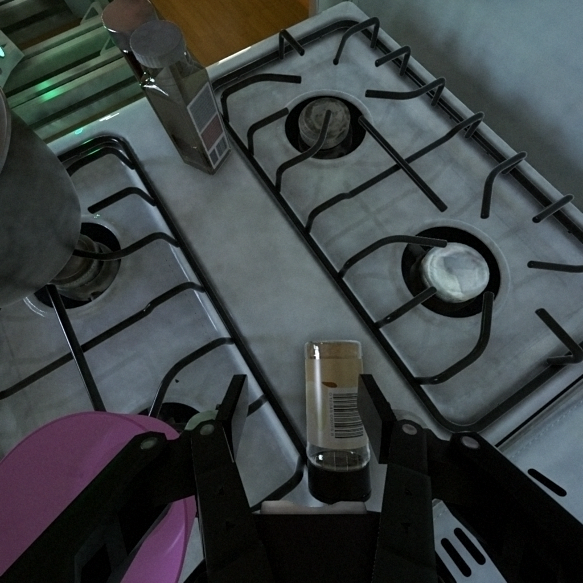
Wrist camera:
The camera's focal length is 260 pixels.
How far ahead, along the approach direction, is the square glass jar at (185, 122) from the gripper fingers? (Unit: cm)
Roughly 11.0 cm.
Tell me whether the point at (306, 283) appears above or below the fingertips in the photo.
Above.
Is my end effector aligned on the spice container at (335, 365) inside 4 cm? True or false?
True.
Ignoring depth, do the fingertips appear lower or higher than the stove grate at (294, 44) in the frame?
Lower.
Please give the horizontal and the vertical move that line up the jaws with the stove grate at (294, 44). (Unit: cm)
0.3 cm to the left and 29.1 cm up.
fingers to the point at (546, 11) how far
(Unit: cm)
Roughly 43.8 cm.
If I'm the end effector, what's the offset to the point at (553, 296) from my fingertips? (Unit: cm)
25.9 cm to the right, 2.1 cm up and 12.2 cm forward.
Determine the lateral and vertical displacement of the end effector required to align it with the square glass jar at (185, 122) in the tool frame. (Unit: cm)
9.4 cm to the left and 17.4 cm up.
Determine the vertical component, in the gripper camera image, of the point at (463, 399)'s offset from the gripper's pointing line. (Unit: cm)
6.4 cm down.
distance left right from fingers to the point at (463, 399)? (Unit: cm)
15.0 cm to the right.
